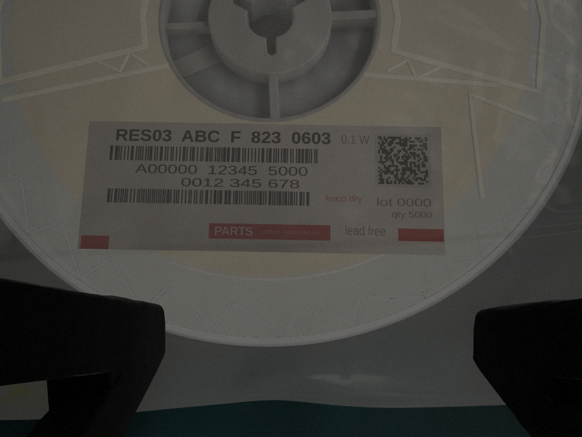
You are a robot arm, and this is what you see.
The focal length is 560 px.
<question>Is the gripper pointing at the spot at pixel (400, 425) tightly enough, meaning within 3 cm? (yes/no)</question>
<answer>No.</answer>
<question>how far is the spot at pixel (139, 425) off the gripper centerline, left or right? Measure in cm.</question>
<answer>left: 4.5</answer>
<question>Check the distance from my fingertips to the spot at pixel (395, 428). Measure in cm. Number only.</question>
<answer>5.3</answer>
